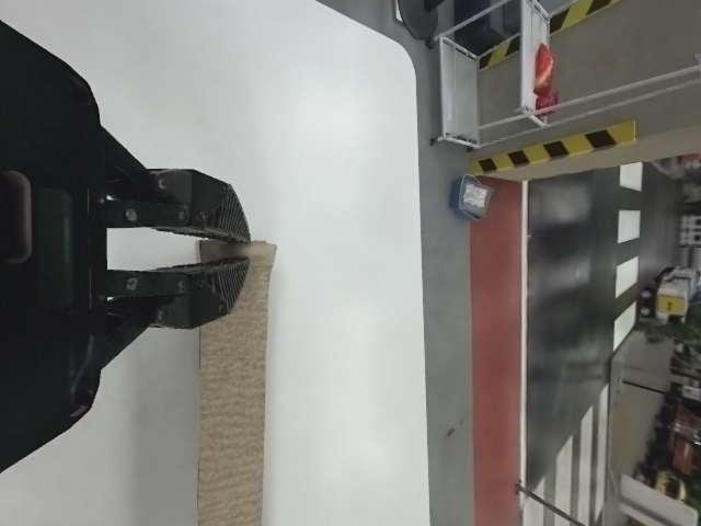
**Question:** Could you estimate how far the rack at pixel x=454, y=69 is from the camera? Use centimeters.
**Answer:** 164.5 cm, roughly.

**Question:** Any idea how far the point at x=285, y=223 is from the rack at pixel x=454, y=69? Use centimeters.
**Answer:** Looks like 183.5 cm.

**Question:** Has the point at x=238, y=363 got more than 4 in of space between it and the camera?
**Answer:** Yes.

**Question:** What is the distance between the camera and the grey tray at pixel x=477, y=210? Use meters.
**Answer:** I'd say 1.838 m.

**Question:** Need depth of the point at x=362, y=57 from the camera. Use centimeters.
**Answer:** Its depth is about 34.6 cm.

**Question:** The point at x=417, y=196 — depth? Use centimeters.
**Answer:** Roughly 41.9 cm.

